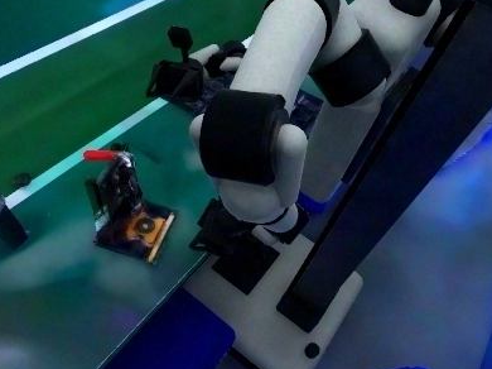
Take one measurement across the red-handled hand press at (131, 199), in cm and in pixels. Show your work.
Actual size: about 24.5 cm
Opposite edges: (124, 141), (139, 260)
Size in the image = sqrt((139 - 124)^2 + (260 - 141)^2) = 120 px
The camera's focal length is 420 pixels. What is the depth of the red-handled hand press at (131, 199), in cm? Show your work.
Distance = focal length * actual size / size in the image = 420 * 24.5 / 120 = 85.8 cm
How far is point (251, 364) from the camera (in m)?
1.30
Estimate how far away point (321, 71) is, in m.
0.56
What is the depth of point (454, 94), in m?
0.62
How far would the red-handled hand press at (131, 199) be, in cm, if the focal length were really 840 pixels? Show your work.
Distance = focal length * actual size / size in the image = 840 * 24.5 / 120 = 171.5 cm
